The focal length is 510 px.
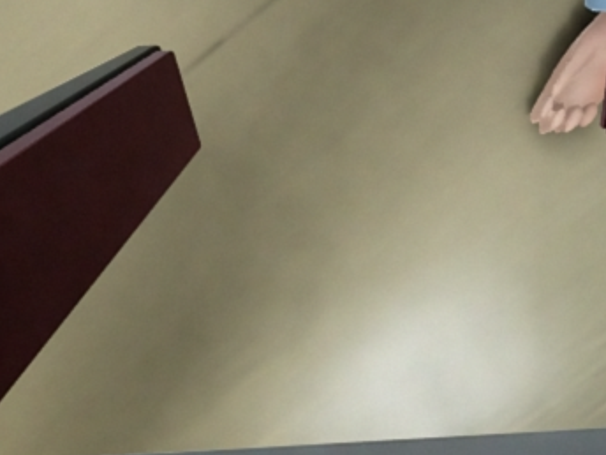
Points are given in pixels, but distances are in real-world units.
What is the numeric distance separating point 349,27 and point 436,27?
0.035 m

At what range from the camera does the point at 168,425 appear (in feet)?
0.841

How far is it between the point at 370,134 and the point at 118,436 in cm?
18.1

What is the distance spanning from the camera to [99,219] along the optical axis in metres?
0.082

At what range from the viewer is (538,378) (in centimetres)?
21.5

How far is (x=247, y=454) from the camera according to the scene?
0.084ft

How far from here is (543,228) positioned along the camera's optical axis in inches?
7.96

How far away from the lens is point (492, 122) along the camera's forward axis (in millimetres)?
199

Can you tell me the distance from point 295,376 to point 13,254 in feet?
0.611

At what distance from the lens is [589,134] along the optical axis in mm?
191

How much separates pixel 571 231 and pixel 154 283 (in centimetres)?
18.4

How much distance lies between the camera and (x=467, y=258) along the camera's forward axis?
21.2cm

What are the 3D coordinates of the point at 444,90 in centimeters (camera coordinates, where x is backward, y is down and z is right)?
(-20.1, -5.7, 6.0)

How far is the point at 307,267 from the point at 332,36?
0.098 metres

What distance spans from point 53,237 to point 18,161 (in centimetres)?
1.0

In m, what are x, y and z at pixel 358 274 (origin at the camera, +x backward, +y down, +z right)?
(-0.224, 0.020, 0.027)

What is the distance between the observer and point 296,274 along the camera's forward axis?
0.230 meters

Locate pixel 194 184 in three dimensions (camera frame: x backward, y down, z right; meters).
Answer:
(-0.231, -0.019, -0.042)
